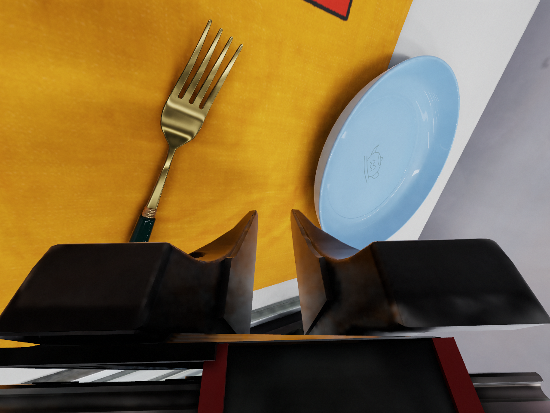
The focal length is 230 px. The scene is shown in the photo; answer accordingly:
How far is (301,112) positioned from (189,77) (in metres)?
0.09

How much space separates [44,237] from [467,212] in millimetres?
550

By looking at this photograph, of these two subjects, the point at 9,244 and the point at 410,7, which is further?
the point at 410,7

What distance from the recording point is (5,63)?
0.342 ft

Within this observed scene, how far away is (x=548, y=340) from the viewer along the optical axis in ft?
1.09

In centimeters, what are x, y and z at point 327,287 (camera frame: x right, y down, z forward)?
(1.5, 2.3, 6.4)

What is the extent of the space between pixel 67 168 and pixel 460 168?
1.753ft

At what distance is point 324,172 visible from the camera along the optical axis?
0.18 m

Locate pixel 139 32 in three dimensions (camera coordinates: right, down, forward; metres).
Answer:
(-0.071, -0.091, 0.121)

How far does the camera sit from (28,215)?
0.13m

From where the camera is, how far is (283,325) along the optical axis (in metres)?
0.31

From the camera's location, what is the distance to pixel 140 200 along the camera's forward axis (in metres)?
0.16

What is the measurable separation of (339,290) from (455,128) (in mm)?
296

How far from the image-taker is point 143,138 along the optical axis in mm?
142

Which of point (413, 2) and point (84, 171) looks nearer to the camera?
point (84, 171)

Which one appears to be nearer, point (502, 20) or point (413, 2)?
point (413, 2)

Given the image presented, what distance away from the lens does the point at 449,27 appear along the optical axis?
22.6 centimetres

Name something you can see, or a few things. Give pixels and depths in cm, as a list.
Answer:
- fork (179,111): 14.2 cm
- blue plate (399,122): 24.5 cm
